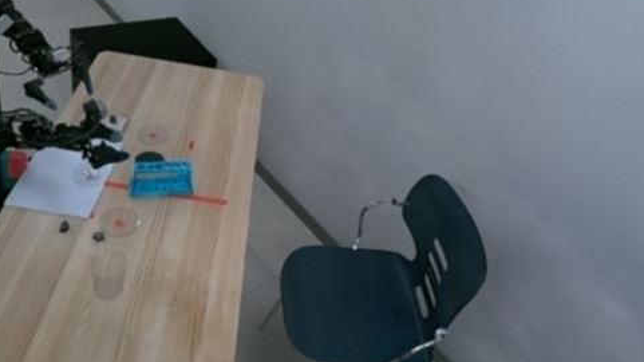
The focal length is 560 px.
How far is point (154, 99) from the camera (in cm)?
182.7
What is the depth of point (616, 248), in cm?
145.0
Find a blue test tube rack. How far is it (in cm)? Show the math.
Position in the image: (169, 187)
Opposite edges: (130, 180), (189, 176)
Size in the image = sqrt((189 - 130)^2 + (180 - 176)^2) = 59 px
Physical size: about 15.7 cm
Distance = focal length * physical size / size in the image = 560 * 15.7 / 59 = 149.0 cm
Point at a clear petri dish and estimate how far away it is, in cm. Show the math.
Position in the image: (114, 217)
Opposite edges: (99, 222), (140, 222)
Size in the image = 140 - 99 = 41 px
Physical size: about 9.9 cm
Distance = focal length * physical size / size in the image = 560 * 9.9 / 41 = 135.2 cm
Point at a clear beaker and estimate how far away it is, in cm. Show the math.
Position in the image: (110, 284)
Opposite edges: (109, 248), (109, 301)
Size in the image = 301 - 248 = 53 px
Physical size: about 11.3 cm
Distance = focal length * physical size / size in the image = 560 * 11.3 / 53 = 119.4 cm
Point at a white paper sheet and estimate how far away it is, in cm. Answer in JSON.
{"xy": [52, 172], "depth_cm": 148.2}
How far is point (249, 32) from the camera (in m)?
2.521
